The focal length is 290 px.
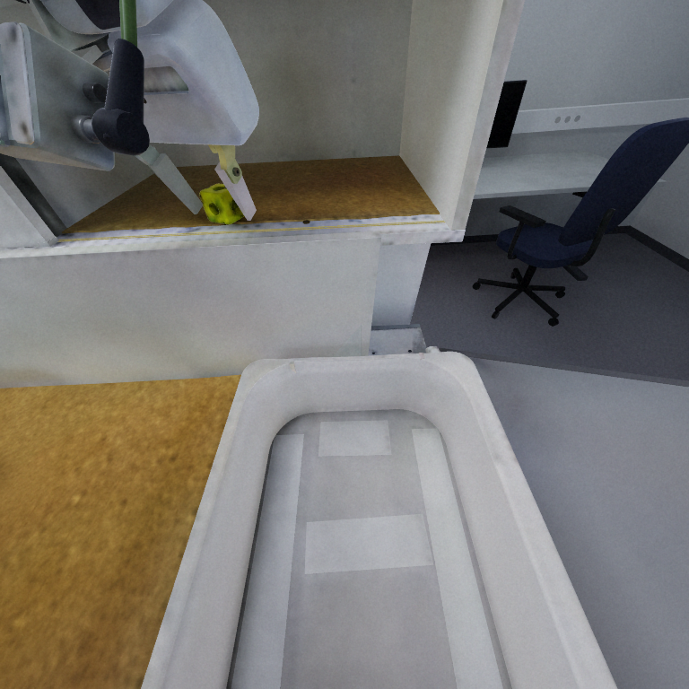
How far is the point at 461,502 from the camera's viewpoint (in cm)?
33.1

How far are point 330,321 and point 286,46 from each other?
1.503 ft

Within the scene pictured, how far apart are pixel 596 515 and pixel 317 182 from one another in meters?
0.734

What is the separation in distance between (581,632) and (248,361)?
0.449 metres

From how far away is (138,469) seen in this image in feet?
1.258

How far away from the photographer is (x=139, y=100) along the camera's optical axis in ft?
0.449

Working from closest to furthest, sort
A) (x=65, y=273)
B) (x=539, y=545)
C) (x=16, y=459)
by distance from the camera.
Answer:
(x=539, y=545) → (x=65, y=273) → (x=16, y=459)

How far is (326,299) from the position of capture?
0.378 metres

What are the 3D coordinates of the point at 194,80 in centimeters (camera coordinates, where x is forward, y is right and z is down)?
(19.7, -10.3, -18.2)

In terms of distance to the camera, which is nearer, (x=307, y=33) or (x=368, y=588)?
(x=368, y=588)

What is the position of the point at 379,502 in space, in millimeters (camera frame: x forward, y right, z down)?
(336, 42, 186)

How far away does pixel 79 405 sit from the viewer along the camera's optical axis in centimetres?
46.3

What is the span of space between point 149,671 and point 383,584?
0.195 metres

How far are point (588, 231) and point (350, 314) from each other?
1.843m

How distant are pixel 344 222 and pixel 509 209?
5.749 feet

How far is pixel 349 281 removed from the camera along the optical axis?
1.176 feet

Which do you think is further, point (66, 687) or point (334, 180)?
point (334, 180)

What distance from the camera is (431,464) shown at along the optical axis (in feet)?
1.193

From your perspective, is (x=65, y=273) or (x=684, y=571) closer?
(x=65, y=273)

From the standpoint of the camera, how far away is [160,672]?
18.3 cm

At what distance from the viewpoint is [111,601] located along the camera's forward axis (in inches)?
11.39

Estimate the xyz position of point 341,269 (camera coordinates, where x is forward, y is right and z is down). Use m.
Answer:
(0.345, -0.004, -0.090)

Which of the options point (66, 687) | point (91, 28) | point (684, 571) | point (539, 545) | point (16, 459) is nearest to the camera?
point (91, 28)
